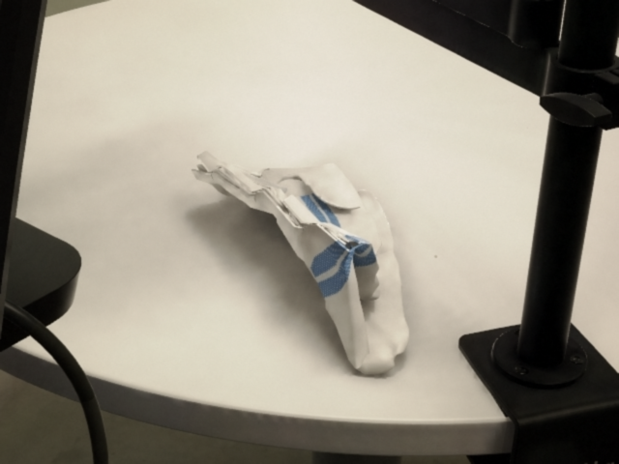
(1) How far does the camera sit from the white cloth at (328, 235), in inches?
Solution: about 23.1 inches
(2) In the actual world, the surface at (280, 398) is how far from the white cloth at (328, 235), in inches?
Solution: about 3.8 inches
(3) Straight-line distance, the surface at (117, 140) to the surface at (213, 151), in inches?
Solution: about 3.4 inches
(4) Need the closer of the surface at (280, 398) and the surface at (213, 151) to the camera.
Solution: the surface at (280, 398)
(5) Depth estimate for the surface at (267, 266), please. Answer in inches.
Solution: about 27.4 inches
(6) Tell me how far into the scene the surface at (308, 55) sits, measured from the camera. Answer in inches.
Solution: about 42.1 inches
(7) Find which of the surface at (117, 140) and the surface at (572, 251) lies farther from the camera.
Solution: the surface at (117, 140)
